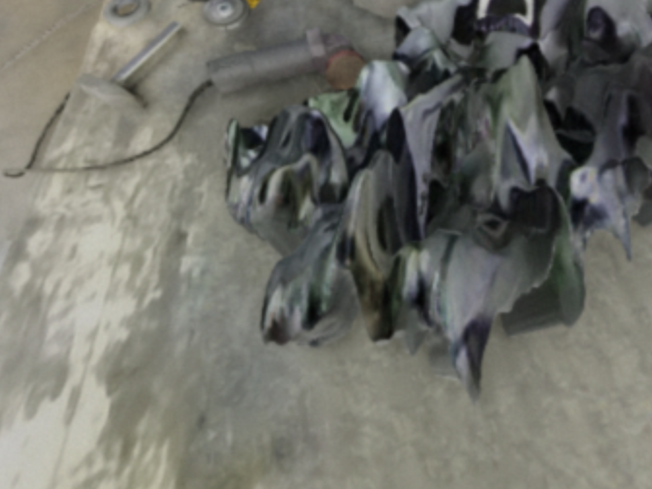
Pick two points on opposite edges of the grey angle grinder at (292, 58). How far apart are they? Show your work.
Real size ≈ 26.0 cm
Opposite edges: (213, 84), (350, 40)
Size in pixels = √((350 − 213)² + (84 − 40)²) = 144 px
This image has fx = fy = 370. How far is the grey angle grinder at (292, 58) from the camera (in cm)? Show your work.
Depth = focal length × real size / size in pixels = 370 × 26.0 / 144 = 66.8 cm
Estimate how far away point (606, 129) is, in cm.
34.1
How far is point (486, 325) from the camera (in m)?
0.275
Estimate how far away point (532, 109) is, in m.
0.345
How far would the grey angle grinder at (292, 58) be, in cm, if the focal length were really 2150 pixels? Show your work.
Depth = focal length × real size / size in pixels = 2150 × 26.0 / 144 = 388.2 cm
